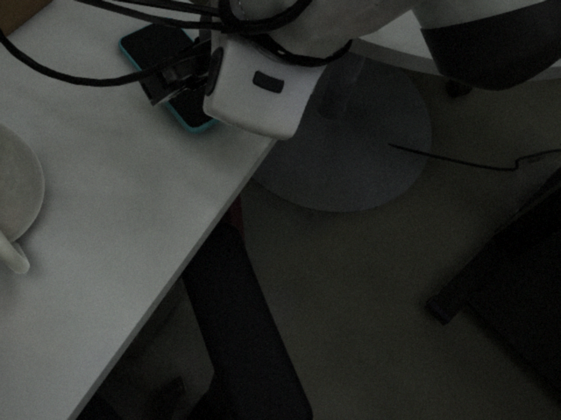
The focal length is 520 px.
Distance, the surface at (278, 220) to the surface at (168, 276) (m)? 0.86 m.
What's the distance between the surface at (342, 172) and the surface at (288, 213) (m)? 0.19 m.
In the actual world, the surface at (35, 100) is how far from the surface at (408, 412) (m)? 1.00 m.
